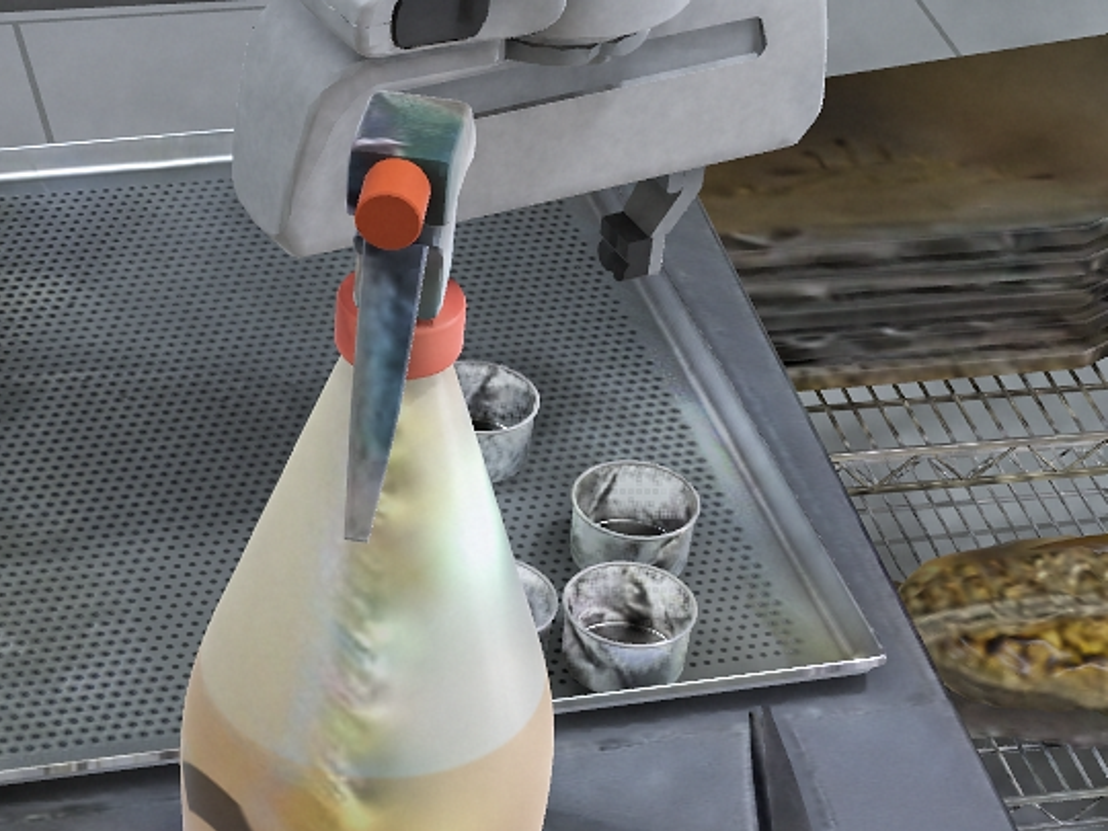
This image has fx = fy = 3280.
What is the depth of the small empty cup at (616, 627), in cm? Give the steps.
Physical size ~ 4.0 cm
Edge pixels: (564, 627), (691, 627)
Size in the image = 691 - 564 = 127 px
Distance from the camera = focal length * physical size / size in the image = 3280 * 4.0 / 127 = 103.3 cm
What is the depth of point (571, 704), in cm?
101.5
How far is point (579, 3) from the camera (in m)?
0.971
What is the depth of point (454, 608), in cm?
85.8
